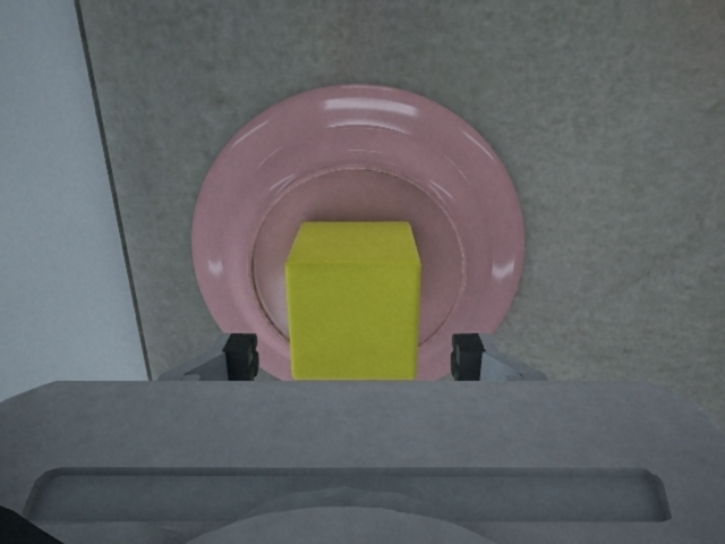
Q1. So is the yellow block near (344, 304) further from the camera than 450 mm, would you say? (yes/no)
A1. No

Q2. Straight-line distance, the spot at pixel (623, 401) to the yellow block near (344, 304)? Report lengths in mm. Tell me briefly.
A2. I'd say 117 mm.

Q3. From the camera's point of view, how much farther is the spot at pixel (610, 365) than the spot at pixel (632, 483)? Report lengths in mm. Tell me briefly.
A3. Something like 217 mm.

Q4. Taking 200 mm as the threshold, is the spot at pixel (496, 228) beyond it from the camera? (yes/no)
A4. Yes

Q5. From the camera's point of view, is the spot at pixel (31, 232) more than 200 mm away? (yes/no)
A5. Yes

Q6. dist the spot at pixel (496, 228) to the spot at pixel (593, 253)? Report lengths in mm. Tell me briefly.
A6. Estimated: 64 mm.

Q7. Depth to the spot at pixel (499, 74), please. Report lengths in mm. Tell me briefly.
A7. It's about 270 mm away.

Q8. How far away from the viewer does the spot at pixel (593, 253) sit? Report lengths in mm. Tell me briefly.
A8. Looks like 307 mm.

